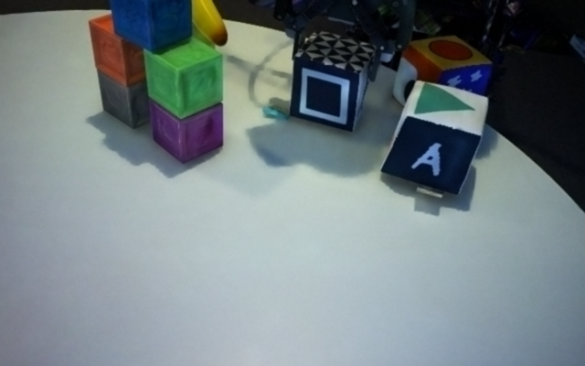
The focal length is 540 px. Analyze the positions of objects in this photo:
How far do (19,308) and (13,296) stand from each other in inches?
0.54

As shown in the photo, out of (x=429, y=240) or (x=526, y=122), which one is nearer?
(x=429, y=240)

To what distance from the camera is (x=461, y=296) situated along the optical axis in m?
0.46

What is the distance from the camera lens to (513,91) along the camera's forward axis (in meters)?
2.29

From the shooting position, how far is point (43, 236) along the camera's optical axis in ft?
1.52

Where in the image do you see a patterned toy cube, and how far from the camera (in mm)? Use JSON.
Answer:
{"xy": [432, 156], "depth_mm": 530}

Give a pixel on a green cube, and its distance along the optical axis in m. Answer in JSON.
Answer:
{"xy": [196, 89], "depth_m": 0.518}

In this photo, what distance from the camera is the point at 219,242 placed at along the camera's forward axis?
1.571 feet

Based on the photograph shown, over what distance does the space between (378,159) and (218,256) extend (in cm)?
22.3

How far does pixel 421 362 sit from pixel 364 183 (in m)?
0.21

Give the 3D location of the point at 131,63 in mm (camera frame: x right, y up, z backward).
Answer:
(-165, 122, -552)

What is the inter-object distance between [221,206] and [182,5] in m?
0.20

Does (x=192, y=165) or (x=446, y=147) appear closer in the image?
(x=446, y=147)

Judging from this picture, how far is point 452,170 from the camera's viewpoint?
53.3 cm

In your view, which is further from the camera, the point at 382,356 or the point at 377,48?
the point at 377,48

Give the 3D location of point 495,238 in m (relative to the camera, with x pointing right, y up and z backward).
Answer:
(0.195, -0.053, -0.516)

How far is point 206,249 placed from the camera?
47.1 centimetres

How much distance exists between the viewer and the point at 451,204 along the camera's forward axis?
0.55m

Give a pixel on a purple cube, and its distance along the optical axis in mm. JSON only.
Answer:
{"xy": [178, 144], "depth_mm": 547}

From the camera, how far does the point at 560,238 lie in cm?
52.4
